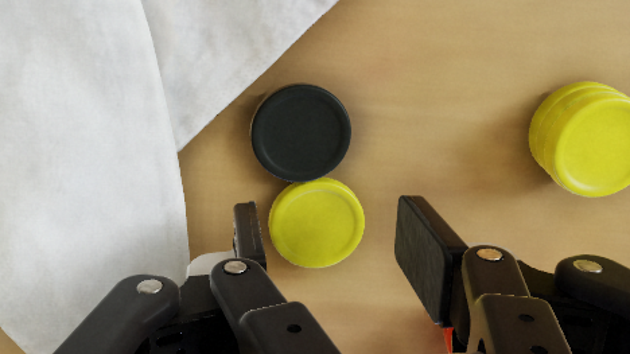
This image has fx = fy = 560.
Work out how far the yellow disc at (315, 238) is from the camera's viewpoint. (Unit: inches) In camera coordinates, the yellow disc at (315, 238) has a depth of 7.5 in.
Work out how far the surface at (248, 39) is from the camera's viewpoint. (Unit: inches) In camera coordinates, the surface at (248, 39) has a depth of 6.2 in.
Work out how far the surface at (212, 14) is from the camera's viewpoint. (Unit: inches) In camera coordinates, the surface at (212, 14) has a depth of 6.1 in.
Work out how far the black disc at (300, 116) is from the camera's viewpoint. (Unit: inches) In camera coordinates, the black disc at (300, 116) has a depth of 6.9 in.
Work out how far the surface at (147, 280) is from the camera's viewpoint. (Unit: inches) In camera coordinates, the surface at (147, 280) has a depth of 4.5 in.
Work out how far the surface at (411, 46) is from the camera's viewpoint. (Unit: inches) In camera coordinates, the surface at (411, 46) has a depth of 7.0 in.
